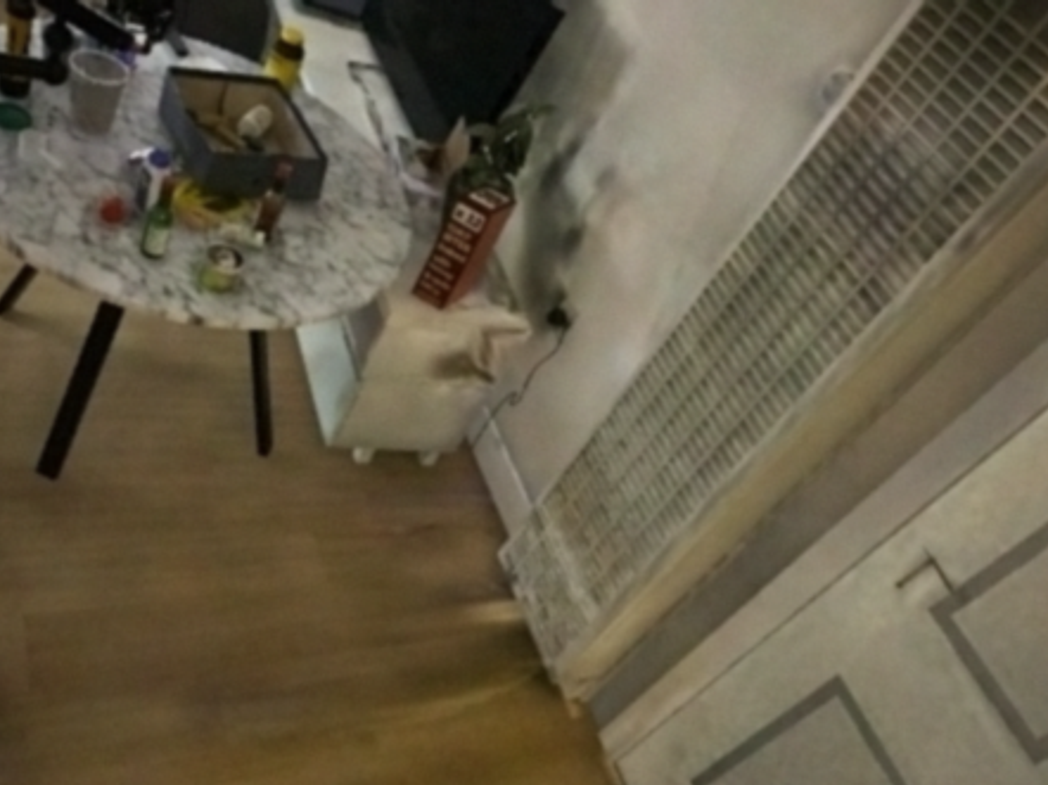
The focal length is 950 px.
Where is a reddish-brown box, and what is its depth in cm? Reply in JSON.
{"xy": [458, 273], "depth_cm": 227.0}
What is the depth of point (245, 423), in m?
2.661
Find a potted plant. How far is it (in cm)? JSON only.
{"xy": [477, 162], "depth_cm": 226.6}
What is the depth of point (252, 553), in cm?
238.7
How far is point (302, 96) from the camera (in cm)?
247.9
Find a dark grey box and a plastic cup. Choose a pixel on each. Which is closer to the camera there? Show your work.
Dark grey box: at (307, 150), depth ≈ 218.3 cm
Plastic cup: at (103, 103), depth ≈ 195.3 cm
Comparison: 195.3 < 218.3
Closer to the camera: plastic cup
